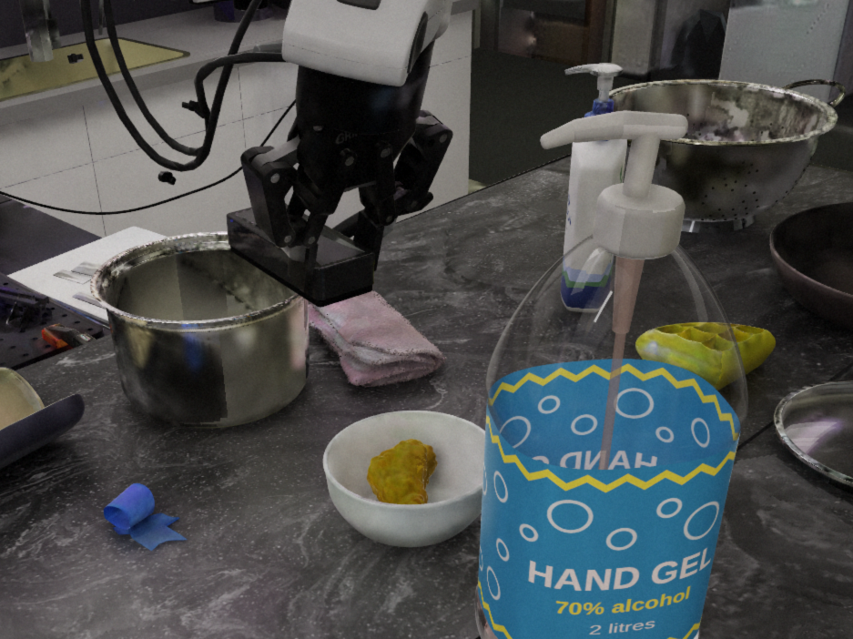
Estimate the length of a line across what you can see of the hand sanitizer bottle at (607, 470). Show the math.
Physical size ≈ 11.7 cm
Edges: (483, 464), (730, 476)
Size in the image = √((730 - 483)² + (476 - 464)²) = 247 px
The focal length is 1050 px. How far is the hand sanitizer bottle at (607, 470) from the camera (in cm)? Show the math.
Distance = focal length × physical size / size in the image = 1050 × 11.7 / 247 = 49.7 cm
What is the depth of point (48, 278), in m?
1.24
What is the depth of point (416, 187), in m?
0.68
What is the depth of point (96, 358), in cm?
92.5
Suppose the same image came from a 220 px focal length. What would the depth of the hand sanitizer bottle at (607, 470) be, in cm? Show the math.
Distance = focal length × physical size / size in the image = 220 × 11.7 / 247 = 10.4 cm
